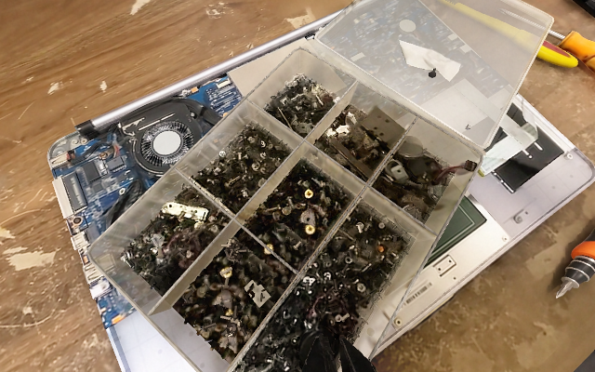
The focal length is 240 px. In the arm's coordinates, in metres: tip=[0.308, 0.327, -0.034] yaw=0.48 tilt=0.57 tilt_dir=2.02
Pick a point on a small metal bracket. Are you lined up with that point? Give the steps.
Small metal bracket: at (257, 297)
Spot straight below the gripper: (323, 324)
Error right in the image ≈ -0.036 m
Error up in the image ≈ 0.014 m
Image right, in the arm's axes = (cos(yaw), sin(yaw)) = (cos(0.48), sin(0.48)) = (0.887, 0.462)
Image up, in the arm's axes = (-sin(yaw), cos(yaw)) = (-0.462, 0.887)
Move = error right * image right + error up * image up = -0.036 * (0.887, 0.462) + 0.014 * (-0.462, 0.887) = (-0.038, -0.004) m
Target = tip + move = (0.308, 0.327) + (-0.038, -0.004) = (0.270, 0.323) m
Length of the move = sqrt((-0.038)^2 + (-0.004)^2) = 0.038 m
Lined up (within 0.02 m)? 0.038 >= 0.02, so no
